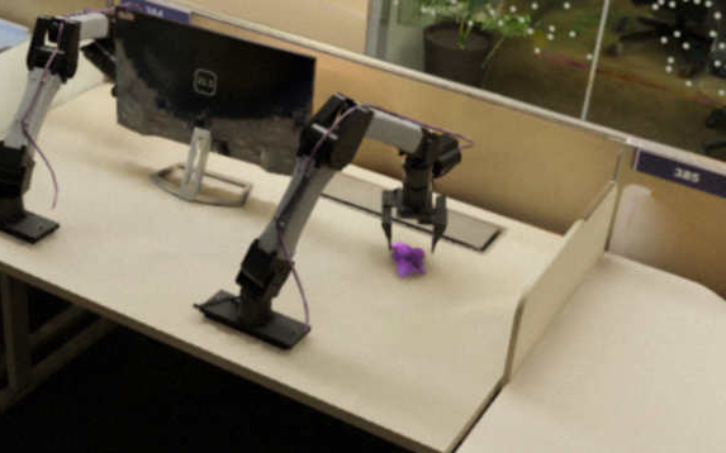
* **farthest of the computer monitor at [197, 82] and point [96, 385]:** point [96, 385]
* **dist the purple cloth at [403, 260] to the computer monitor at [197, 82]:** 60 centimeters
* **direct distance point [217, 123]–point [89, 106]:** 56 centimeters
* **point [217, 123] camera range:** 261 centimeters
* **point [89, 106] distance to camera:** 302 centimeters
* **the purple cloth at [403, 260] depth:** 250 centimeters
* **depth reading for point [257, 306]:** 223 centimeters
